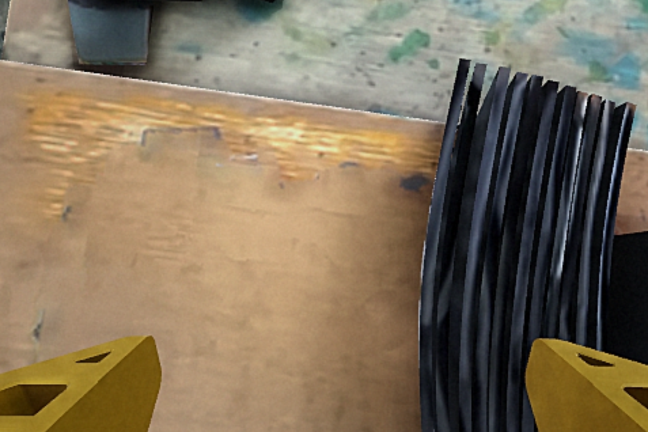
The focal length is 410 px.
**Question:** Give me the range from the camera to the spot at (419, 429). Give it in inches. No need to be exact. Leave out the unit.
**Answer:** 6

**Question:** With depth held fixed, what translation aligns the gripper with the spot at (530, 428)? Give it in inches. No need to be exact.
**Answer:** right: 2 / down: 2

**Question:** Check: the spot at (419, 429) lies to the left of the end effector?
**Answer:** No

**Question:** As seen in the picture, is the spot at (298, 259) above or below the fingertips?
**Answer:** Above

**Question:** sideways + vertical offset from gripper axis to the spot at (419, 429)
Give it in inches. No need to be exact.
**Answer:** right: 1 / down: 3

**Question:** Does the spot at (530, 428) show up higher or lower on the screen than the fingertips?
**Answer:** Lower

